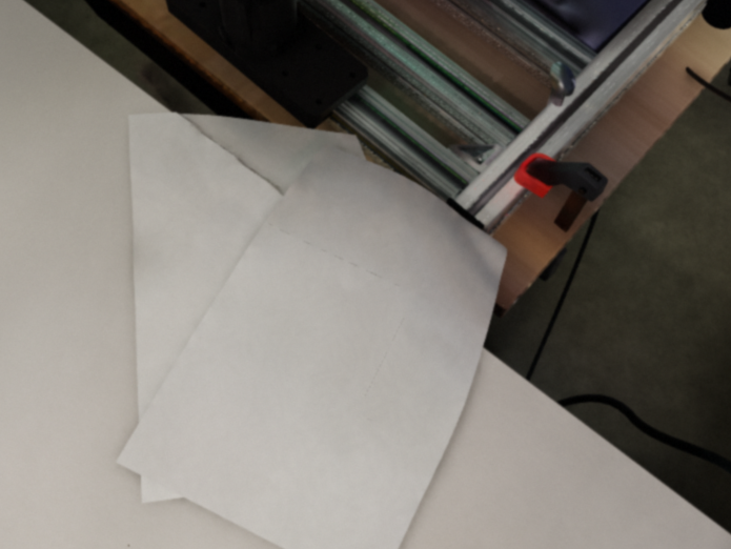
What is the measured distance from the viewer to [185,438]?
1.618ft

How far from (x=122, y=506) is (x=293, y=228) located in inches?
8.17

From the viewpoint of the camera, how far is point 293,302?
0.532 m

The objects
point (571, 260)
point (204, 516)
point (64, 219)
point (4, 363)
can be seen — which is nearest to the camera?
point (204, 516)

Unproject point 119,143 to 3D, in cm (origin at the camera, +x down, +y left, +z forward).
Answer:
(-9.4, 17.7, 58.1)

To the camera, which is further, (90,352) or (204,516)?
(90,352)

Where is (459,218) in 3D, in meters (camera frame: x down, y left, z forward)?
(-0.043, -0.071, 0.592)

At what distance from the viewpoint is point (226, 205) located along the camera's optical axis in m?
0.564

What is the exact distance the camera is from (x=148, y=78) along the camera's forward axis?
1647 mm

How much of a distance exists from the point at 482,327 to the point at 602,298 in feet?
3.385

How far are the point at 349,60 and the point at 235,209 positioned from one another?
0.641 feet

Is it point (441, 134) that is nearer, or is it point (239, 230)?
point (239, 230)

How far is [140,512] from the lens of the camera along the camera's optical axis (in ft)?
1.570

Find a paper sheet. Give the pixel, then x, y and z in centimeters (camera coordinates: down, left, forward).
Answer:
(290,463), at (11.6, 4.6, 49.0)

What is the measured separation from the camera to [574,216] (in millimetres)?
657

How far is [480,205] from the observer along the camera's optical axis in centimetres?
65.8

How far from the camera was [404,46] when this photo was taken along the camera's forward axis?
0.720 metres

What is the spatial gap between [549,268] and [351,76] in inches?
10.04
